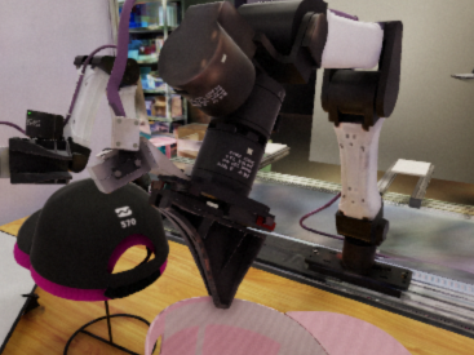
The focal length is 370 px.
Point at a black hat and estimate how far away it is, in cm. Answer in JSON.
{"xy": [53, 240], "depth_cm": 42.7}
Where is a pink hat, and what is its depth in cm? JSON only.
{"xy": [70, 294], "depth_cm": 43.7}
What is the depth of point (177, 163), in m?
1.562
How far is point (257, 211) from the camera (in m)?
0.314
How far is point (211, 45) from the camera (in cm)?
25.5
